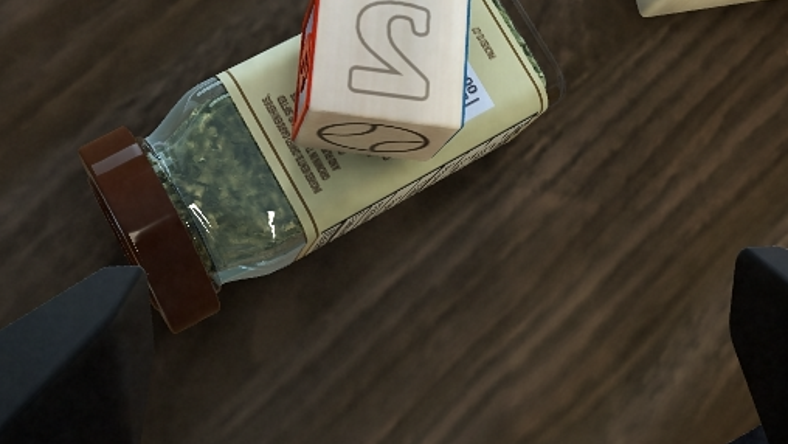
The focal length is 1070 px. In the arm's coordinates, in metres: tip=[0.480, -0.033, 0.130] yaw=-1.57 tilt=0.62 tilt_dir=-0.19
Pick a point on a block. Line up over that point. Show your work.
Block: at (352, 59)
Where the gripper would land: (305, 363)
Offset right in the image ≈ 0.003 m
Offset up in the image ≈ 0.055 m
Image right, in the arm's axes = (cos(yaw), sin(yaw)) = (cos(-1.57), sin(-1.57)) = (0.001, -1.000)
Image up, in the arm's axes = (-sin(yaw), cos(yaw)) = (1.000, 0.001)
Move = offset right × image right + offset up × image up = 0.003 × (0.001, -1.000) + 0.055 × (1.000, 0.001) = (0.055, -0.003) m
New position = tip + move = (0.480, -0.033) + (0.055, -0.003) = (0.535, -0.036) m
Length of the move = √(0.055² + (-0.003)²) = 0.055 m
Lined up to begin with (within 0.02 m)? 0.055 ≥ 0.02, so no
